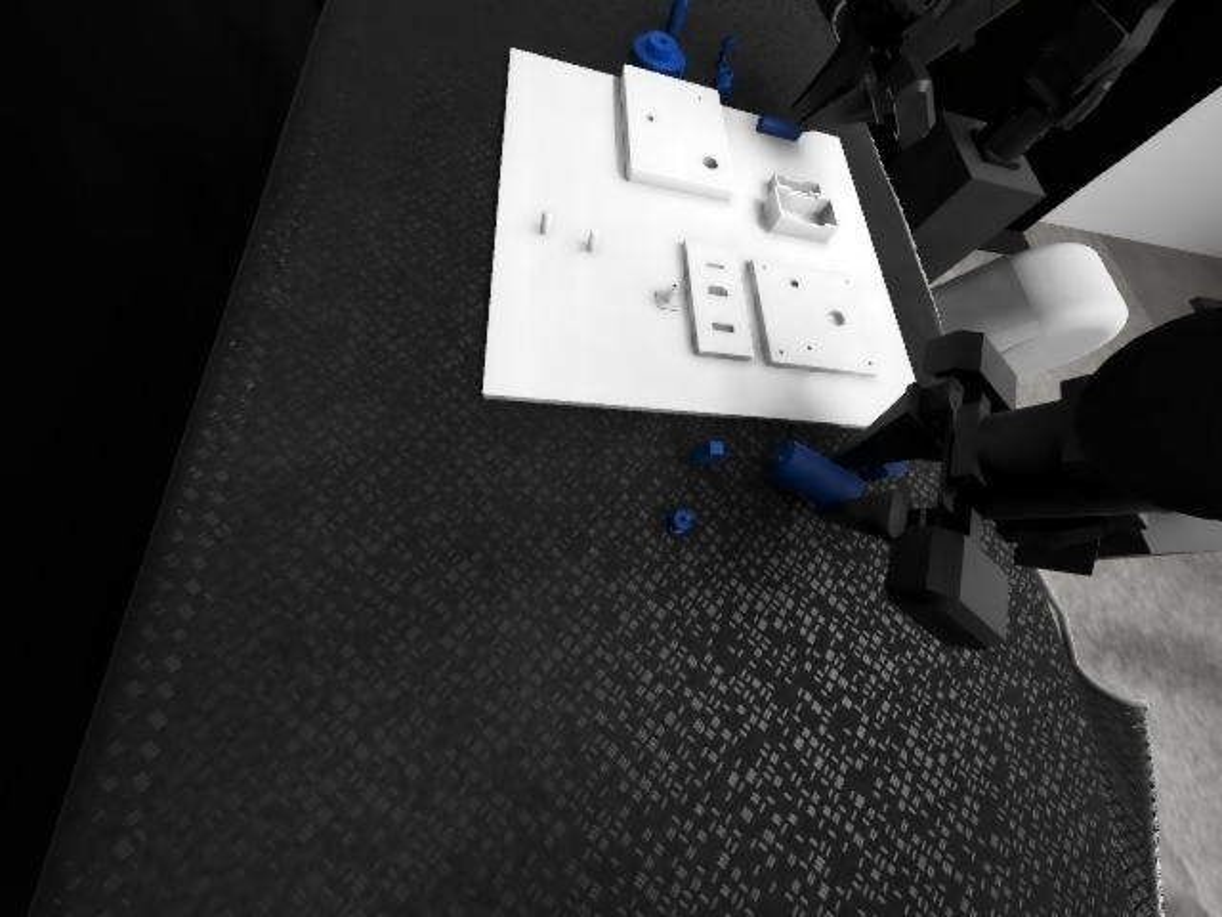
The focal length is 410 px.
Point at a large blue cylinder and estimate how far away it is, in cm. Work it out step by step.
Position in the image: (795, 469)
Endpoints: (803, 498), (826, 458)
Size in the image = sqrt((826 - 803)^2 + (498 - 458)^2) = 46 px
Real size ≈ 3.3 cm
Depth = focal length * real size / size in the image = 410 * 3.3 / 46 = 29.4 cm
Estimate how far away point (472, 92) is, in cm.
38.2
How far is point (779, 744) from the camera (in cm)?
25.3
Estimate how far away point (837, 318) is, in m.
0.384
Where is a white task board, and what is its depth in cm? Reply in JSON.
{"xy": [703, 276], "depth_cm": 35.3}
